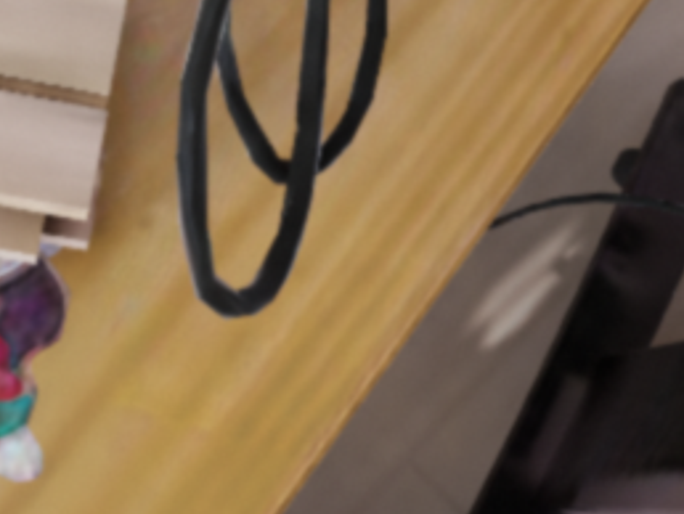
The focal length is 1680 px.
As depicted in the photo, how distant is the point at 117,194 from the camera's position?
16.96 inches

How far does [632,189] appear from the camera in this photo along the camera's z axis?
4.460 feet

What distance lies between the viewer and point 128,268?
0.429 meters

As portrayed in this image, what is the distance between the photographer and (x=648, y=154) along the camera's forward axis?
4.480 feet

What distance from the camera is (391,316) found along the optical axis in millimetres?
441

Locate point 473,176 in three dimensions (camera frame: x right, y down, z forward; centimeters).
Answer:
(3.4, -2.1, 45.0)

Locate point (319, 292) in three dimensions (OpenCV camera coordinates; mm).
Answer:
(-6, 9, 438)

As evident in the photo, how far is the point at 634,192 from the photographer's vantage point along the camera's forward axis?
135.8 centimetres

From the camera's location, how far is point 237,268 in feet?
1.425

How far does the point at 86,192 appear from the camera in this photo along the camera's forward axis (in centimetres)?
38.4

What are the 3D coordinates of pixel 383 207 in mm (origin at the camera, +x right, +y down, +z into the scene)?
(11, -13, 444)

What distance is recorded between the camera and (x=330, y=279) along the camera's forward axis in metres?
0.439
